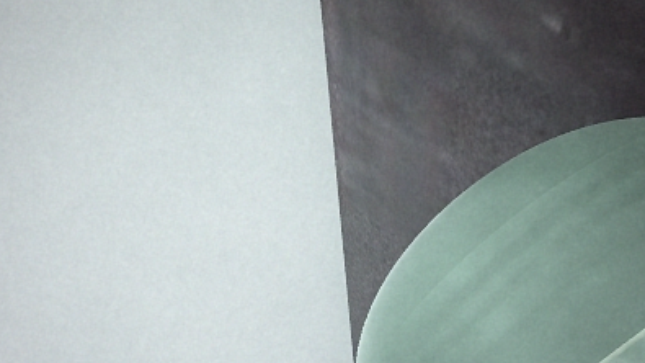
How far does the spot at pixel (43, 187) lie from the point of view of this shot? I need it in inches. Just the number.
19
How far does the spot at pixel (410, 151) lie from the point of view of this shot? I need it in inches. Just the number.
20
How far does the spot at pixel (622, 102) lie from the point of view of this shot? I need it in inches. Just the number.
12
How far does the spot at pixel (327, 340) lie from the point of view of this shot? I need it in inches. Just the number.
35
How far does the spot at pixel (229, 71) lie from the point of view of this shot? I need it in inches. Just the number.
21
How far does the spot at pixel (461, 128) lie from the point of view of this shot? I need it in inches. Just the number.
17
